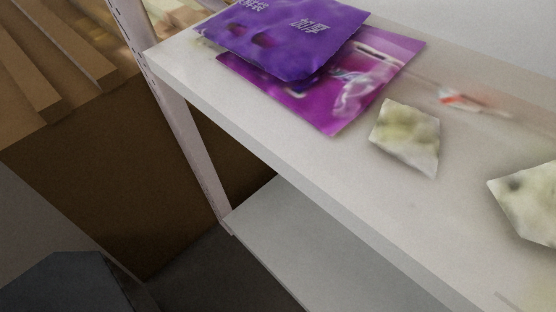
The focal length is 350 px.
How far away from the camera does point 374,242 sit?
266 mm

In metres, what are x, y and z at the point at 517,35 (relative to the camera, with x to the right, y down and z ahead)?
(0.261, -0.131, 0.377)

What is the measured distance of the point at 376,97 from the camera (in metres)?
0.34

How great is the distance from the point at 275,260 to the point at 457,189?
1.648 feet

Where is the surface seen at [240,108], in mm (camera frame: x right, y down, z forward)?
(-38, -49, 356)

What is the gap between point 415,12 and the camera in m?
0.43

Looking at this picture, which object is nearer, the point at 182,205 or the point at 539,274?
the point at 539,274

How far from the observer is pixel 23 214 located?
3.261 ft

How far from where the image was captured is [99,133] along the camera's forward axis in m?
0.54

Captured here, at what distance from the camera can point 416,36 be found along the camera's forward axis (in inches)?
15.71

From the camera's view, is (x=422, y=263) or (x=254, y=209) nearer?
(x=422, y=263)

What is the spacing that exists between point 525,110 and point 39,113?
0.56 meters

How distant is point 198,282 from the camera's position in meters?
0.80

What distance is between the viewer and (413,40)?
1.274 ft

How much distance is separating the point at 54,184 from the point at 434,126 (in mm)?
540

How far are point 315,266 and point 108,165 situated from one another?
428mm

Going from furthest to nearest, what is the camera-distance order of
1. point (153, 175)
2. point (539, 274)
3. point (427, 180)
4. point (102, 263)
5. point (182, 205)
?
point (182, 205)
point (153, 175)
point (102, 263)
point (427, 180)
point (539, 274)

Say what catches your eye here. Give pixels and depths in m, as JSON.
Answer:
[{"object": "small crumpled scrap", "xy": [402, 127], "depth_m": 0.302}, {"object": "purple plastic bag", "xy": [261, 34], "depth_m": 0.380}]
